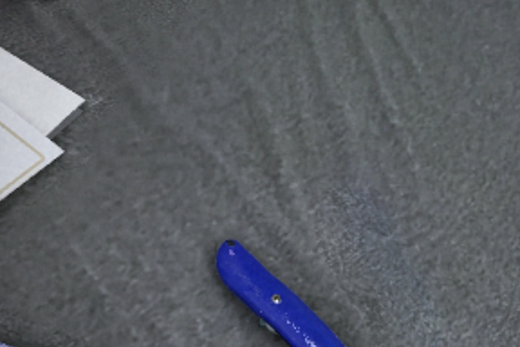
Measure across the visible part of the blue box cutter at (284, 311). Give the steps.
True span ~ 3.4 cm
Opposite edges: (267, 330), (298, 296)
Span in the image = sqrt((298 - 267)**2 + (330 - 296)**2) = 46 px
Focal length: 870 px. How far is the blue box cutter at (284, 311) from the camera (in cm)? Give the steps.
Depth = focal length * true span / span in the image = 870 * 3.4 / 46 = 64.3 cm
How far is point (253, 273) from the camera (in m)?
0.627
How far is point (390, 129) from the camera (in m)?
0.742
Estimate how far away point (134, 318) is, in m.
0.602
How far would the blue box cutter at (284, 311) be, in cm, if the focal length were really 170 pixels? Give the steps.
Depth = focal length * true span / span in the image = 170 * 3.4 / 46 = 12.6 cm
